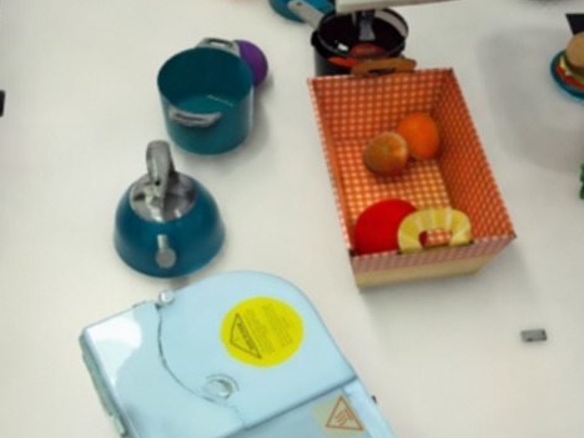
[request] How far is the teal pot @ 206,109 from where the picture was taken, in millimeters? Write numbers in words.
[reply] one thousand one hundred fifty-five millimetres
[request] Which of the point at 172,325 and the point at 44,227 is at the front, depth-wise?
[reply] the point at 172,325
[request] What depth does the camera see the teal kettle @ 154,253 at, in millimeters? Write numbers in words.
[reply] nine hundred sixty-nine millimetres
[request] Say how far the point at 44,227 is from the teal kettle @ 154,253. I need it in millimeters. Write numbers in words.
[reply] one hundred fifty-two millimetres
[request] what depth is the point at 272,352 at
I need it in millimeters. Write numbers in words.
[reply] seven hundred nine millimetres
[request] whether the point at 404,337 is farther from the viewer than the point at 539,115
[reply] no
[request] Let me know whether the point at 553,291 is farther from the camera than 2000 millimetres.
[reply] no
